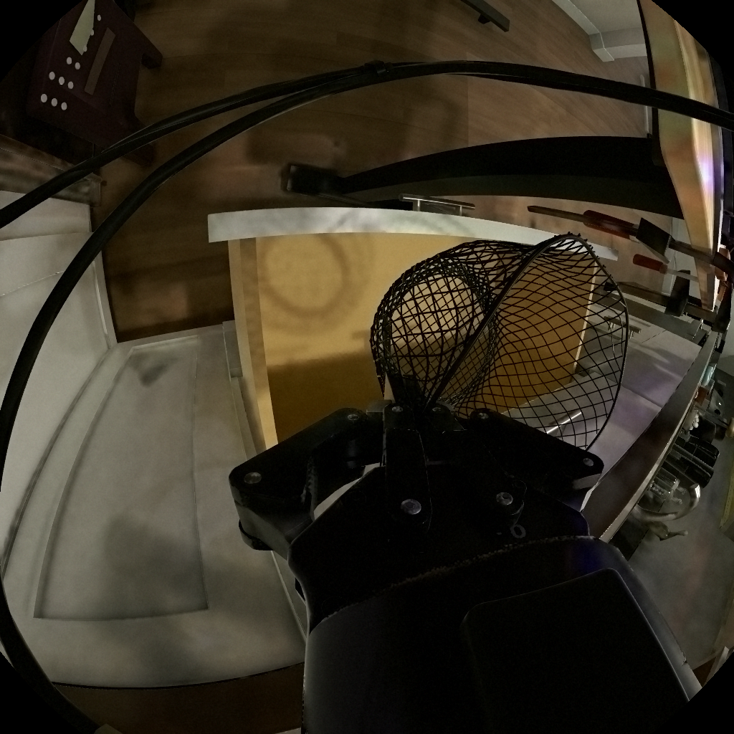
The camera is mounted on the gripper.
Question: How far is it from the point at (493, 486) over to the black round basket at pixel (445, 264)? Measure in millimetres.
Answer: About 181mm apart.

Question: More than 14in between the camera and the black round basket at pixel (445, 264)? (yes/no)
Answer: No.

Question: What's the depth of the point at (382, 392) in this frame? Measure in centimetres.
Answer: 18.6cm, roughly.

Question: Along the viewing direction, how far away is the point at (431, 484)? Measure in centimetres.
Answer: Close to 8.9cm.

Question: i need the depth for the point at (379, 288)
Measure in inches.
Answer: The depth is 21.7in.

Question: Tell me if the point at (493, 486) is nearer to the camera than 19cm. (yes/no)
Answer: Yes.

